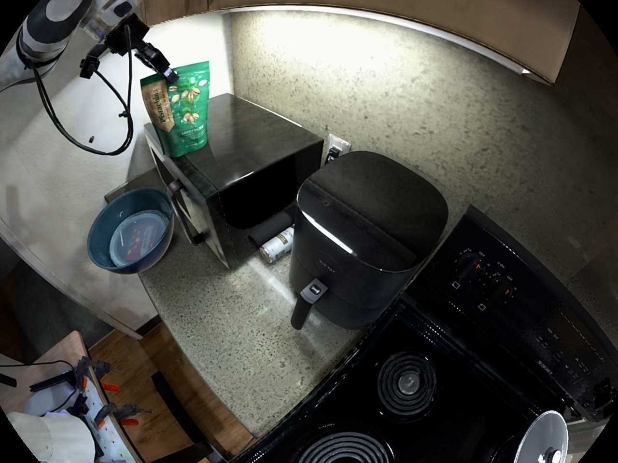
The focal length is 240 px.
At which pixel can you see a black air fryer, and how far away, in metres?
(364, 207), 0.405 metres

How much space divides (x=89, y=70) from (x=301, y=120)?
0.560 meters

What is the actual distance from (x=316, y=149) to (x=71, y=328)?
2079 millimetres

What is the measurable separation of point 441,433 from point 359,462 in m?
0.190

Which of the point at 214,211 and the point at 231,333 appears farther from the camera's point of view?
the point at 231,333

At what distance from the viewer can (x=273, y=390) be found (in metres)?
0.455

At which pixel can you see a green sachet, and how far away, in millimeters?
[186,123], 452 millimeters

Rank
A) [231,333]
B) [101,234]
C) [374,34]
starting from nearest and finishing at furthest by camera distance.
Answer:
[374,34] < [231,333] < [101,234]

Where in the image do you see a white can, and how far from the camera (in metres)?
(269, 254), 0.623 metres

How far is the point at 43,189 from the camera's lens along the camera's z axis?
1.406 ft

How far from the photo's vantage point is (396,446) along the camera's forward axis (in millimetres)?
342

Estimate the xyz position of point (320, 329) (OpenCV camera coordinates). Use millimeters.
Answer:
(28, 236, 555)

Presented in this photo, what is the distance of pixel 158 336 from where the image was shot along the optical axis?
1233 mm

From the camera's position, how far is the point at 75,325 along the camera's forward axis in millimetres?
1118

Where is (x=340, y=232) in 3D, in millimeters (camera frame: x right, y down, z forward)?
(48, 1, 373)

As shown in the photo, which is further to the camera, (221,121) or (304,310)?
(221,121)

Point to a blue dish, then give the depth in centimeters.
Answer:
(109, 224), 59.6 centimeters

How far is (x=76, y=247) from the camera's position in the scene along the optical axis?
0.628 m

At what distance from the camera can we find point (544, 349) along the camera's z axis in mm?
284

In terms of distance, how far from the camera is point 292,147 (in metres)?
0.529

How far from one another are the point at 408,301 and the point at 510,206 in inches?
12.51
